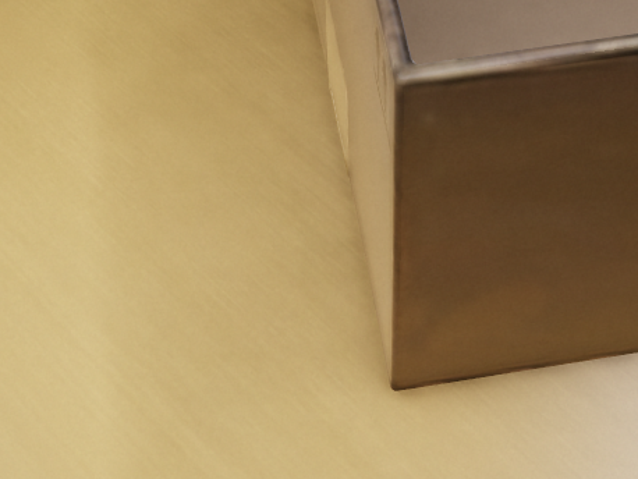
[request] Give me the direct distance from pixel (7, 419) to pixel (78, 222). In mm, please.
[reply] 123 mm
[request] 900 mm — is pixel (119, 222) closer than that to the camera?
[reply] yes
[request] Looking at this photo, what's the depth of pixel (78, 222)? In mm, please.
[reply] 640 mm
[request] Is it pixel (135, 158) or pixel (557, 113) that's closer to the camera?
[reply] pixel (557, 113)
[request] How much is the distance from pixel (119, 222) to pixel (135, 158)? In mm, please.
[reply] 45 mm
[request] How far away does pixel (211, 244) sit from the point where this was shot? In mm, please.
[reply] 630 mm
